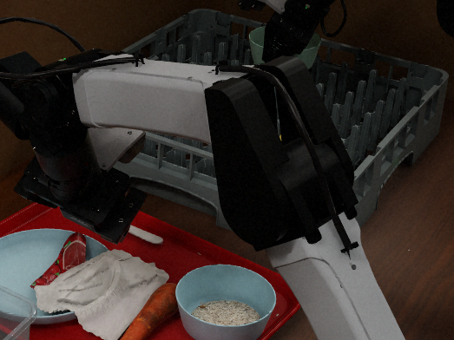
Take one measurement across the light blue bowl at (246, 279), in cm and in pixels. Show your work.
Actual span ≈ 11.8 cm
Edge pixels: (177, 307), (274, 307)
Apparent span = 274 - 177 = 97 px
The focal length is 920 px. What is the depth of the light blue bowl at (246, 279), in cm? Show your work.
Distance from the camera = focal length * actual span / apparent span = 920 * 11.8 / 97 = 111.9 cm
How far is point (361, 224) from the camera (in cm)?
131.1
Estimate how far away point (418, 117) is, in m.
1.42
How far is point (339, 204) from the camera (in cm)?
71.2
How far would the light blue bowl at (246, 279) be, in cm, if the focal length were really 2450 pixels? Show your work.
Distance from the camera = focal length * actual span / apparent span = 2450 * 11.8 / 97 = 298.0 cm
